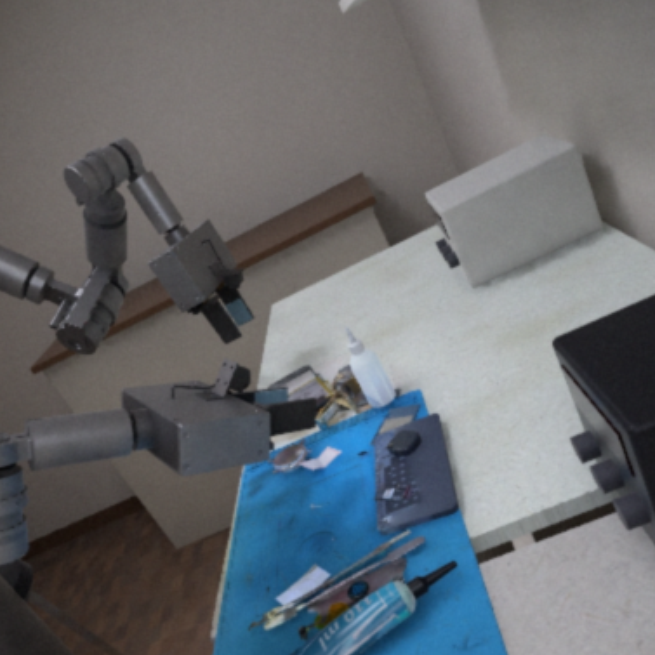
What distance separates pixel (x=219, y=641) from the camera, in cm? No need to be exact.
Answer:
57 cm
How far does the grey phone chassis at pixel (x=428, y=487) sit from the blue silicone mat at pixel (x=443, y=617), in cm? No need to be exact.
Answer:
15 cm
Length of the straight line joining pixel (x=607, y=598) and the white paper at pixel (x=317, y=577), in cm? No need to be exact.
Answer:
25 cm
Give the depth of the white paper at pixel (x=317, y=577) relative to the camera. Answer in cm. No need to be exact.
Answer:
58 cm
Depth to the grey phone chassis at pixel (x=428, y=487), please. Answer in cm. No need to be exact.
Answer:
61 cm
